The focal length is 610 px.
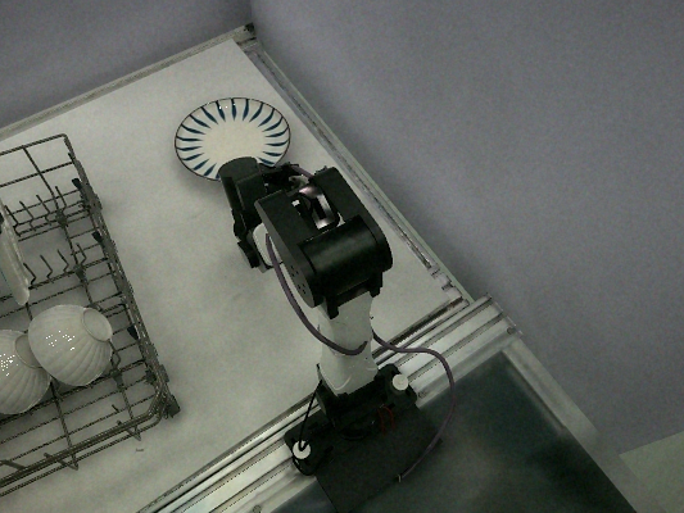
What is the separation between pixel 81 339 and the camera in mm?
821

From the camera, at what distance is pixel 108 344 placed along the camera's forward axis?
2.822 feet

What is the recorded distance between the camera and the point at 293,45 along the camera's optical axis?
1195 mm

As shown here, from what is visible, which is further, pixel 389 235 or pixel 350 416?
pixel 389 235

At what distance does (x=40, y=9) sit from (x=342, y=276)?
2.554 feet

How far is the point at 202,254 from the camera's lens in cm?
103.2

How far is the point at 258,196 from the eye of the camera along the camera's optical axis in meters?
0.840

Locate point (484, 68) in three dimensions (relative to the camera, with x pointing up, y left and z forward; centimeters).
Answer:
(23.2, -17.6, 76.0)

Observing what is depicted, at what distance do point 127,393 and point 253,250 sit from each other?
0.308 meters

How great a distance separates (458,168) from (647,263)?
1.032 ft

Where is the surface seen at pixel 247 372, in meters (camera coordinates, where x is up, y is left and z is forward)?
(-0.179, 0.146, 0.944)

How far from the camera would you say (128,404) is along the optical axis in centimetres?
87.5

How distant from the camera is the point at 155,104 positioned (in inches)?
46.09

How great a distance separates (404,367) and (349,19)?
55.5 cm

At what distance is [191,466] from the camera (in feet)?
2.877

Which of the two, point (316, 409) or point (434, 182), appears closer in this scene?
point (316, 409)
